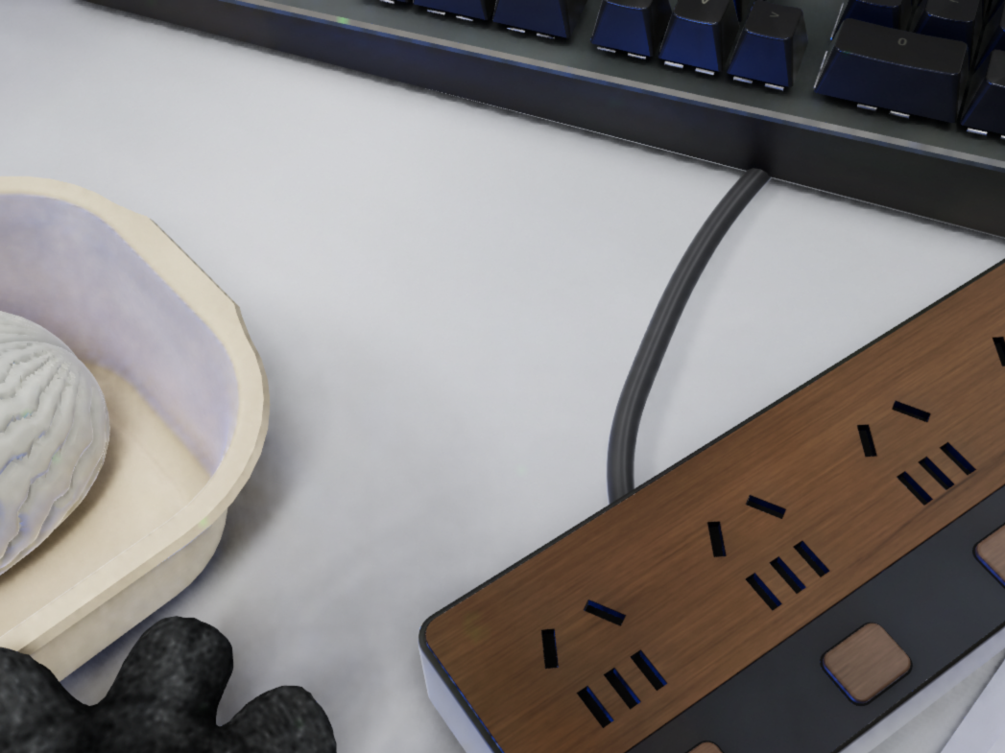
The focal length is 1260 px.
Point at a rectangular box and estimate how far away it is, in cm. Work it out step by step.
Pixel: (806, 627)
Endpoints: (749, 416), (941, 696)
Size in pixels = √((941 - 749)² + (696 - 416)²) = 340 px
Real size ≈ 7.0 cm
Distance from the camera = focal length · real size / size in pixels = 1260 · 7.0 / 340 = 25.9 cm
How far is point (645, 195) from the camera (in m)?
0.35
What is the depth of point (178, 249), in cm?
27.7
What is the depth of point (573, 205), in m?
0.35
